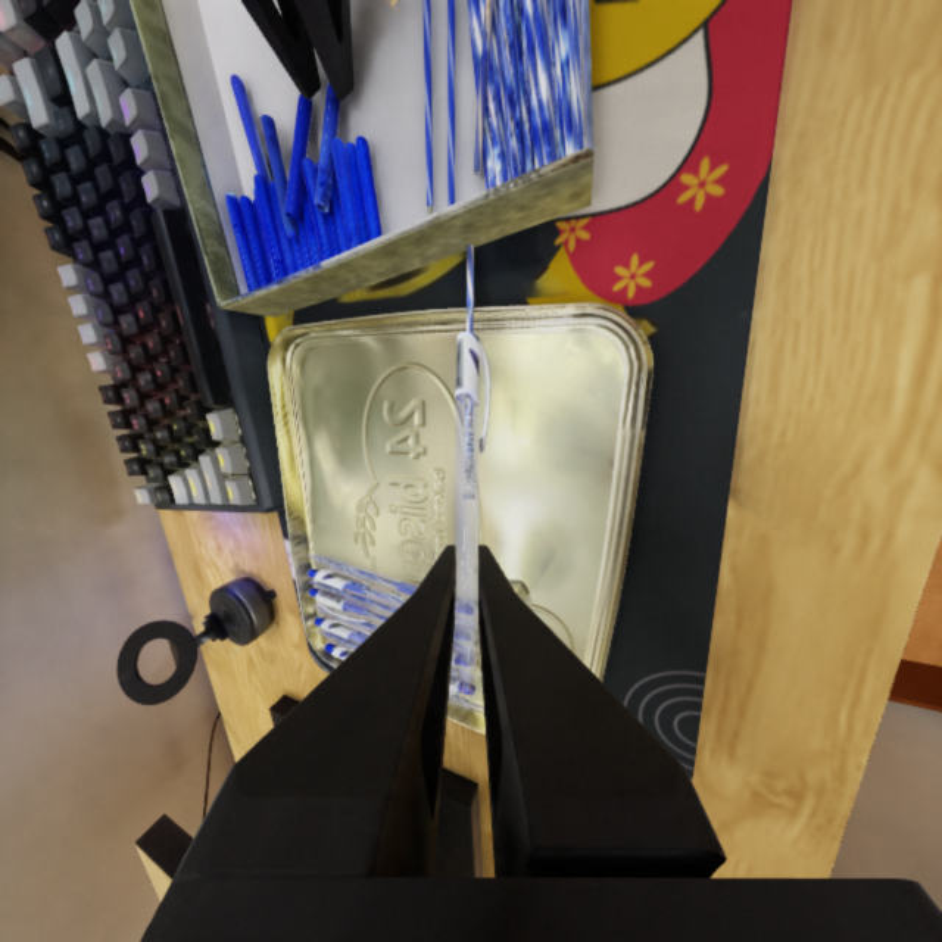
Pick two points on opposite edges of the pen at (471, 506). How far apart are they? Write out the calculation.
True size ≈ 13.0 cm
Endpoints: (468, 694), (474, 334)
Size in the image = √((474 − 468)² + (694 − 334)²) = 360 px
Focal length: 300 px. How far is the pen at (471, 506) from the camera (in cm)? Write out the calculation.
Distance from the camera = focal length × true size ÷ size in the image = 300 × 13.0 ÷ 360 = 10.8 cm
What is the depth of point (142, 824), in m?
0.36
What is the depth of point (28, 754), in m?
0.29
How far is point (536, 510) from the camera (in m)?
0.17
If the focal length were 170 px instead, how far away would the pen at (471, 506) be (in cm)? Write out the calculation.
Distance from the camera = focal length × true size ÷ size in the image = 170 × 13.0 ÷ 360 = 6.1 cm
